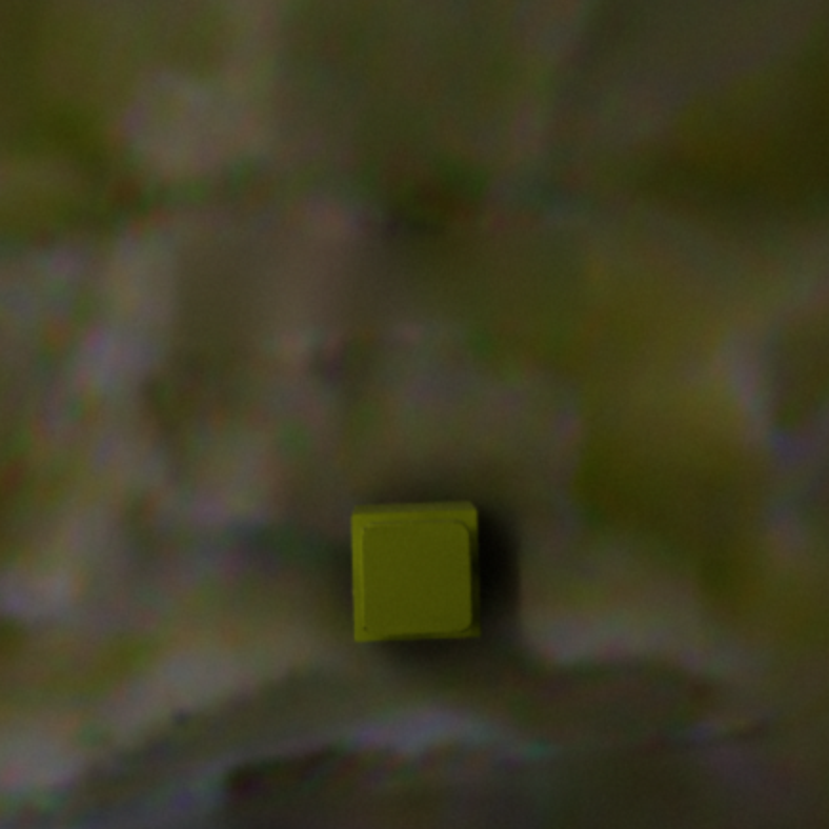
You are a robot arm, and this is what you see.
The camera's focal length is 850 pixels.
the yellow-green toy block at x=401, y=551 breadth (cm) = 1.6
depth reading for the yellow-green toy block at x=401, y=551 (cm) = 10.4
